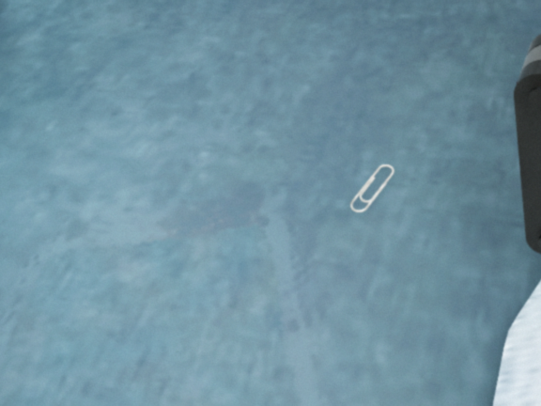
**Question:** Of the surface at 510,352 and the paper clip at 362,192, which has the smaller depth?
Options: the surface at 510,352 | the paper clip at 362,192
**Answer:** the surface at 510,352

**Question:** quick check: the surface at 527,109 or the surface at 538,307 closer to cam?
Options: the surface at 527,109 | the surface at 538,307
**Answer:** the surface at 527,109

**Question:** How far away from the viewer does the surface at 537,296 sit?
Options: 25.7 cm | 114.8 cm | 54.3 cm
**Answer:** 25.7 cm

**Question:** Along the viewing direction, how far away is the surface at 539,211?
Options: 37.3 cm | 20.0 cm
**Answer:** 20.0 cm

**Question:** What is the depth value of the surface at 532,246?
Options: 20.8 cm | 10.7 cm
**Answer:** 20.8 cm

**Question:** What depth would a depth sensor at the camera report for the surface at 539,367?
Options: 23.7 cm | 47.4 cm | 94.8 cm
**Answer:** 23.7 cm

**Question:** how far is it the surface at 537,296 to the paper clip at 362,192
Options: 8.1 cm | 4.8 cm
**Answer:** 8.1 cm

